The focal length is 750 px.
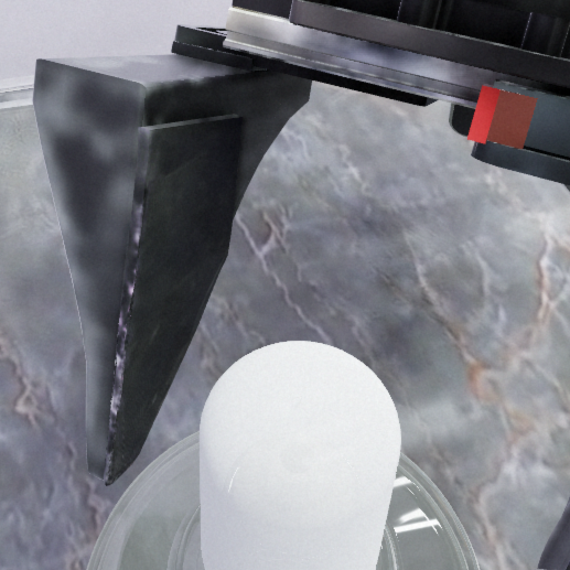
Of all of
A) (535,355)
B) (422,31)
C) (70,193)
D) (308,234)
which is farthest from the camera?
(308,234)

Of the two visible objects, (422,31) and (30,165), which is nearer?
(422,31)

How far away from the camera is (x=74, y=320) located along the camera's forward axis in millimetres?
242

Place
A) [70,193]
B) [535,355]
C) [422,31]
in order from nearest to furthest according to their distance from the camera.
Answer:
1. [422,31]
2. [70,193]
3. [535,355]

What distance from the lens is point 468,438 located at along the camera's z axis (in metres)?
0.219

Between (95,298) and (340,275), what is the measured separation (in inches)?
5.19

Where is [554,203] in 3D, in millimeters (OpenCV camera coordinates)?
(103, -31, 287)

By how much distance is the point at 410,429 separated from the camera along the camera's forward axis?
0.220m

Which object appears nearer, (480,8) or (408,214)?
(480,8)

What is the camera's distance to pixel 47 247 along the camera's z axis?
0.862ft

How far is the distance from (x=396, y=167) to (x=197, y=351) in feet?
0.381

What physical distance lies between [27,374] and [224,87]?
11.9cm

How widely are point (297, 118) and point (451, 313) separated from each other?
0.116 m

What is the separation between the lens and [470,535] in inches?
7.86

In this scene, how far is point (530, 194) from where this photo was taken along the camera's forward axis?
29.0cm

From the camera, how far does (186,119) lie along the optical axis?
14.2cm

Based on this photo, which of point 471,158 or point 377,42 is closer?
point 377,42

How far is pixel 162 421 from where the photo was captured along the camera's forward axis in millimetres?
219

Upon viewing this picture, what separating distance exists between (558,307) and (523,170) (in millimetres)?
156

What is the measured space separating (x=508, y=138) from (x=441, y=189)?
183mm

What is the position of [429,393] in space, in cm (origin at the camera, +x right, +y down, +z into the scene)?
(4.4, 3.3, 22.8)

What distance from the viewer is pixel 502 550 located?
0.197 m

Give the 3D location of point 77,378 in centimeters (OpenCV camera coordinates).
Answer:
(-6.2, 2.8, 22.8)
